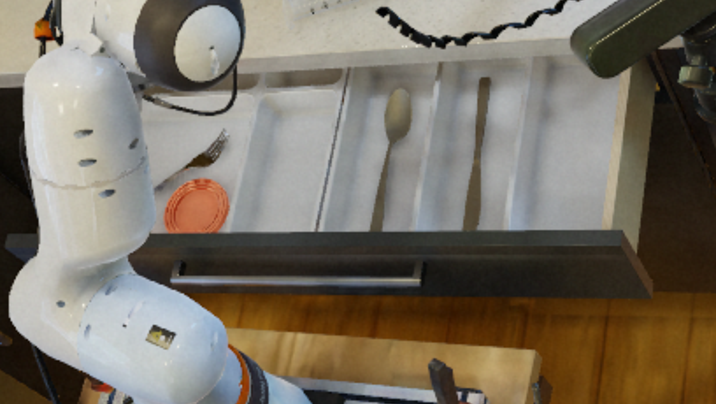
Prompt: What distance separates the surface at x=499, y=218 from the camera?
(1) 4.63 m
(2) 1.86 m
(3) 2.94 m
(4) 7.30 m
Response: (2)

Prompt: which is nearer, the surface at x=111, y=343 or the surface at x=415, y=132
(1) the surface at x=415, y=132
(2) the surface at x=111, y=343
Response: (2)

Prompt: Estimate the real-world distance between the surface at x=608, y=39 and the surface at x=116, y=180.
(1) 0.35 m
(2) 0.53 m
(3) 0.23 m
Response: (2)

